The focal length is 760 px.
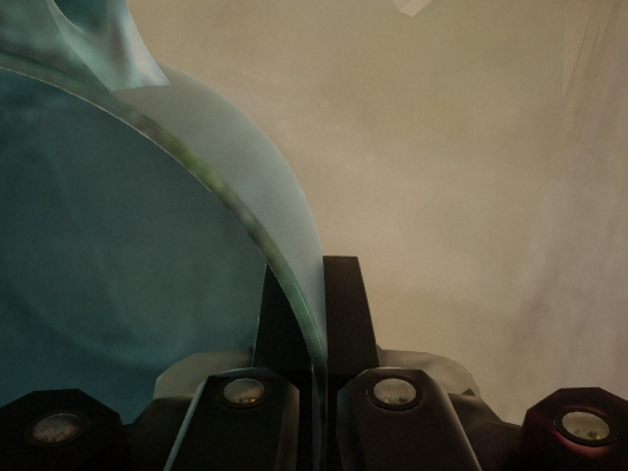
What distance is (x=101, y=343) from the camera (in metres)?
0.169

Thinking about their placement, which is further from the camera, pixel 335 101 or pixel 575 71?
pixel 335 101

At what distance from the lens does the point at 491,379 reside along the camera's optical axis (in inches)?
15.61

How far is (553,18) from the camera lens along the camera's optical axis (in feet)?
1.099

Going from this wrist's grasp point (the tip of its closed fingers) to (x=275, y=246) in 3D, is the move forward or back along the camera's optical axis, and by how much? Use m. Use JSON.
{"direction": "back", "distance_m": 0.039}

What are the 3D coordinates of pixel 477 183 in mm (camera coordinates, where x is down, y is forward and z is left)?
(-25, 365, -79)

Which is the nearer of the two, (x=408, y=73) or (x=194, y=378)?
(x=194, y=378)

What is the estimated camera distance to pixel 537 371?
381mm

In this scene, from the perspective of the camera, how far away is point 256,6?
1.165ft

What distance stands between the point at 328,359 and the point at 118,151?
79 mm

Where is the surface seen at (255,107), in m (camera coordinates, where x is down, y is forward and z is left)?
(-0.063, 0.374, 0.029)

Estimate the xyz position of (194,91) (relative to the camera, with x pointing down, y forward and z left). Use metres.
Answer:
(-0.021, 0.113, 0.018)

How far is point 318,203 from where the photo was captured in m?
0.385

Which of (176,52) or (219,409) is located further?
(176,52)

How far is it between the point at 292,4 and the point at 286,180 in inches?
10.04

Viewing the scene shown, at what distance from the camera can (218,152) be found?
0.304 feet

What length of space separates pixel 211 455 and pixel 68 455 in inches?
0.53

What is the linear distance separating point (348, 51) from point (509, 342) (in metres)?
0.167

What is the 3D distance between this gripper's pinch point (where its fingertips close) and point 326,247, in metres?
0.265

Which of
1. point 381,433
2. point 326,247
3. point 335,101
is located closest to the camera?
point 381,433

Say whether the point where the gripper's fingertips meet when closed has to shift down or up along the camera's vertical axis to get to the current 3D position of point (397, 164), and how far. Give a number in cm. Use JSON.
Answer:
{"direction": "up", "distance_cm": 4.8}

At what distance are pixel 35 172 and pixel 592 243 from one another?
0.268 m

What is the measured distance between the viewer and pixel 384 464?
6.9 cm

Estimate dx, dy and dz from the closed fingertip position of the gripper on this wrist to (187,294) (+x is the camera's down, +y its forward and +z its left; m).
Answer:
(0.000, 0.034, 0.027)

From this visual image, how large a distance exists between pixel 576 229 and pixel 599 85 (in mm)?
66

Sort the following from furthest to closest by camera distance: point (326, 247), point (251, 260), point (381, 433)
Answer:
point (326, 247)
point (251, 260)
point (381, 433)

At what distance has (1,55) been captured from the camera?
83 millimetres
